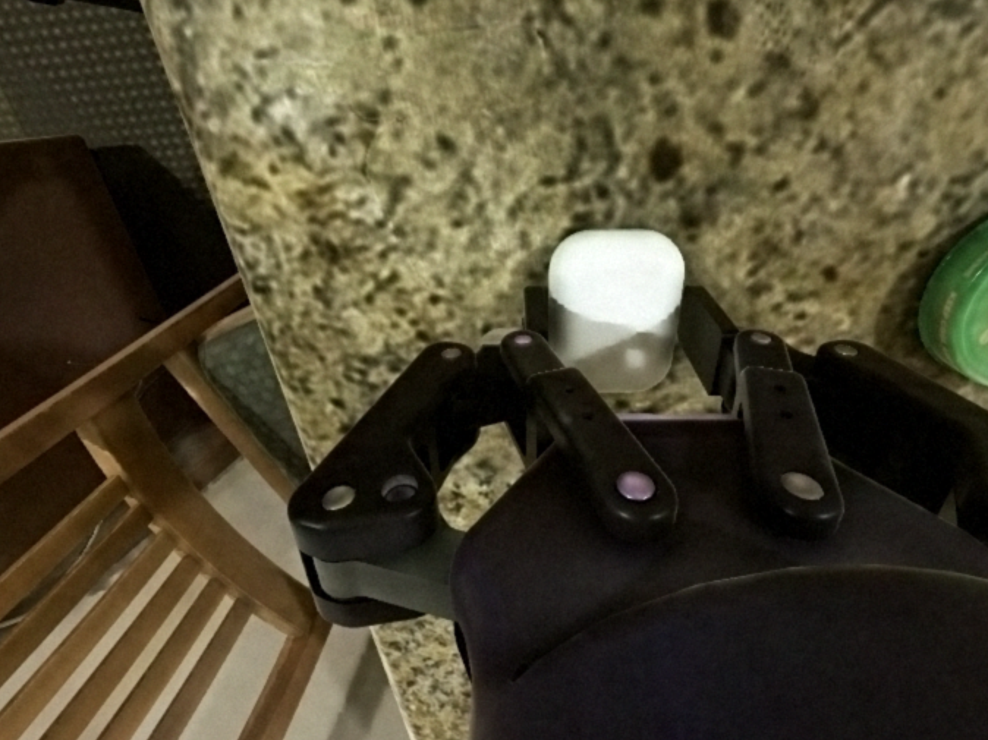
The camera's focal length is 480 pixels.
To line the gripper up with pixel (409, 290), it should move 0.073 m left and 0.004 m up.
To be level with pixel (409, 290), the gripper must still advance 0.005 m.
